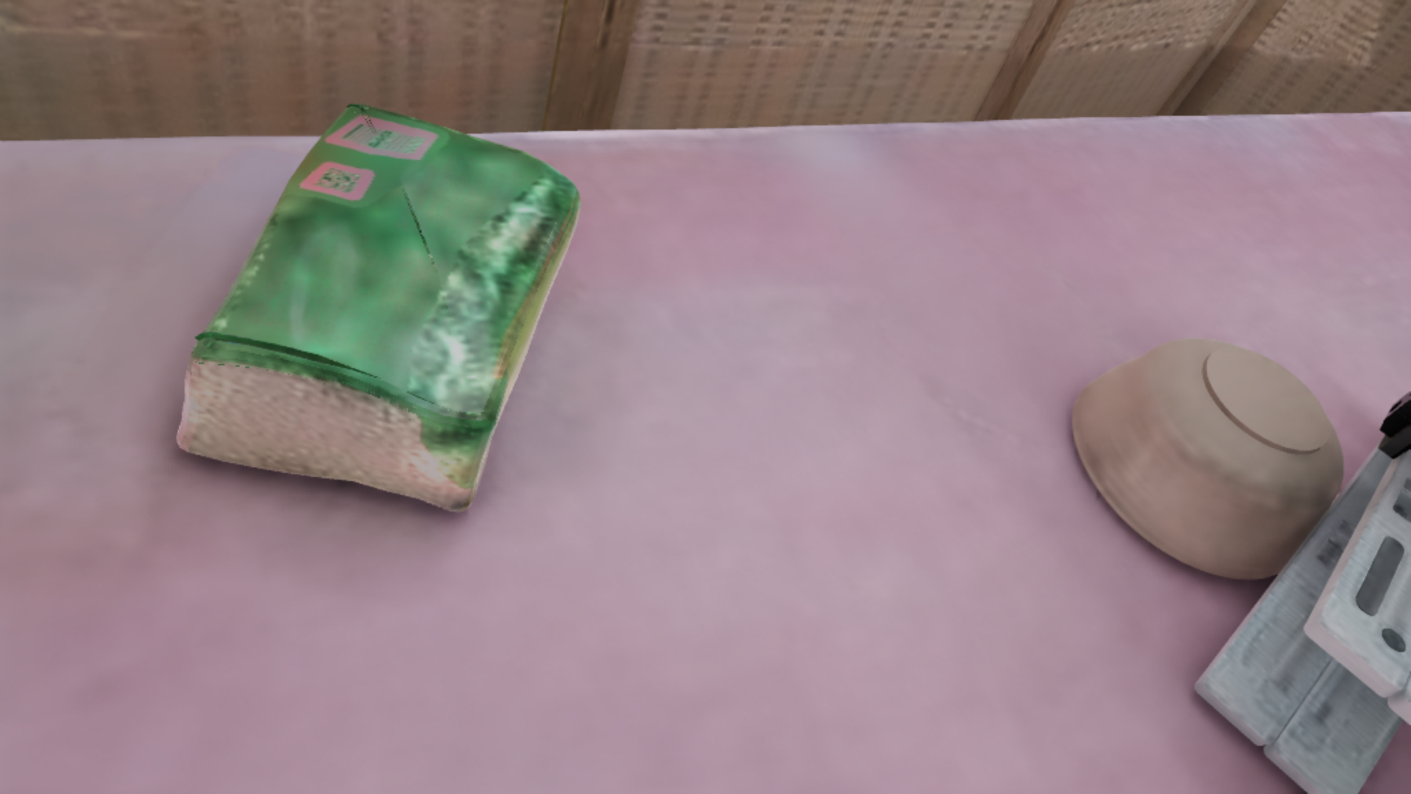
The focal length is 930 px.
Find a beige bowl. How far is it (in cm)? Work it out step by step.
Pixel: (1177, 410)
Opposite edges: (1140, 535), (1272, 359)
Size in the image = √((1272 − 1140)² + (535 − 359)²) = 220 px
Real size ≈ 10.0 cm
Depth = focal length × real size ÷ size in the image = 930 × 10.0 ÷ 220 = 42.3 cm
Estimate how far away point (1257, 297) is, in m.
0.553
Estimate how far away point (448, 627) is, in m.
0.296
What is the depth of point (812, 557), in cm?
35.0
